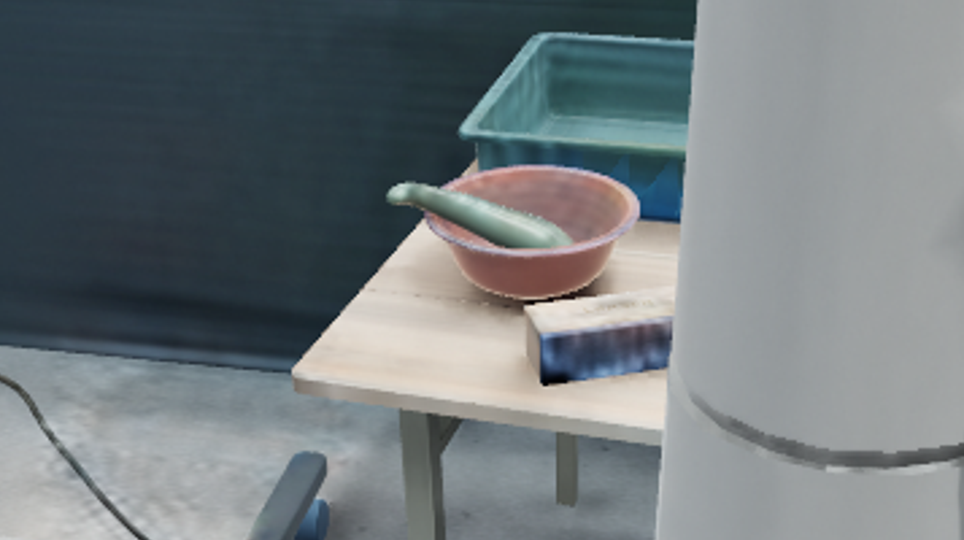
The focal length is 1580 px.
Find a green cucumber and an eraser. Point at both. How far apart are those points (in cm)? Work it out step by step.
Green cucumber: at (482, 217), depth ≈ 120.8 cm
Eraser: at (563, 346), depth ≈ 109.6 cm
Difference across the image ≈ 12.2 cm
Depth difference = 120.8 - 109.6 = 11.2 cm
Distance = √(difference across the image² + depth difference²) = √(12.2² + 11.2²) = 16.6 cm
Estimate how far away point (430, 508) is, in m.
1.267
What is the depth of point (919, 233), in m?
0.557
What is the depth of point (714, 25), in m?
0.570
